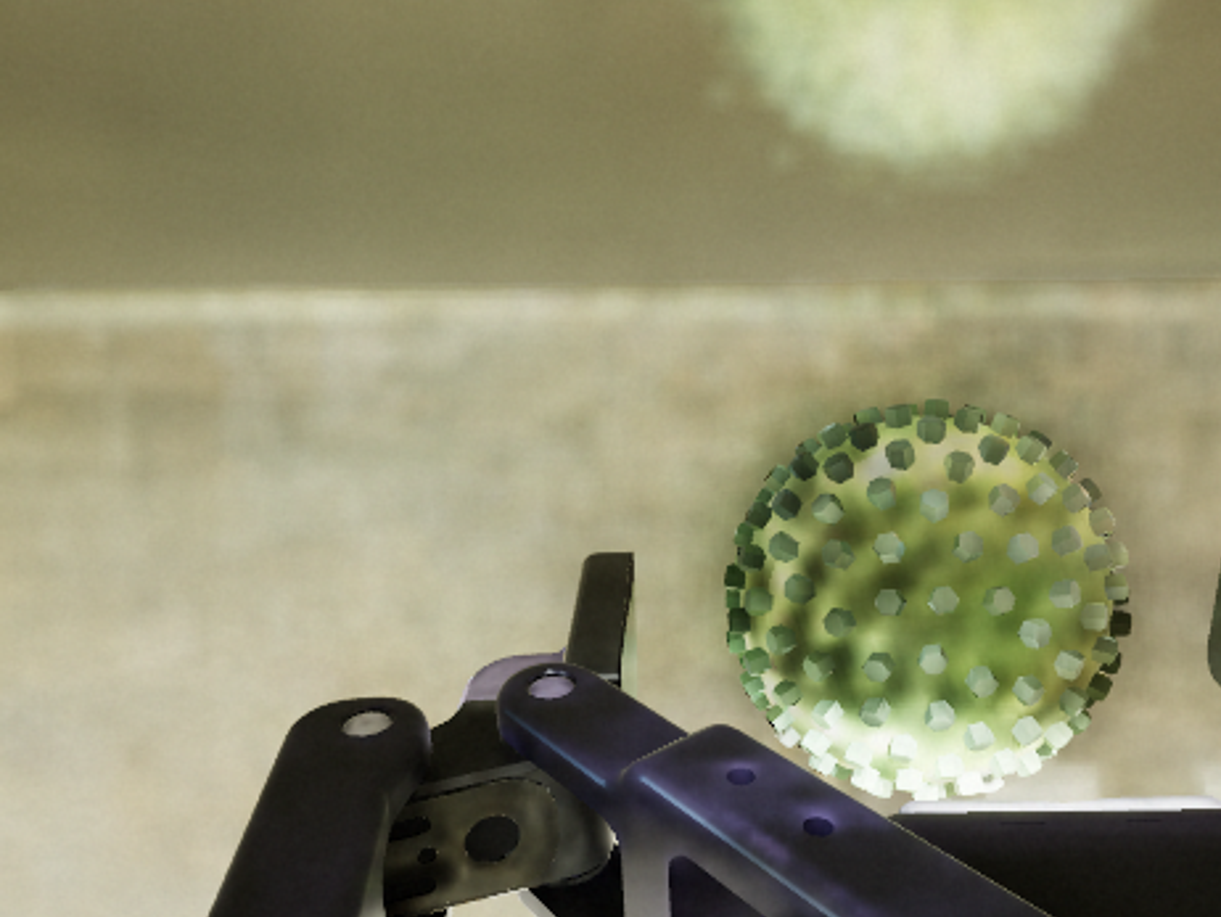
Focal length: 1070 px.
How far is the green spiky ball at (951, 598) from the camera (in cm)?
16.4
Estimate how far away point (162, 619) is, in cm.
19.6
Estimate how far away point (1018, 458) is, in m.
0.162
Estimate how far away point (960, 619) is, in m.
0.155
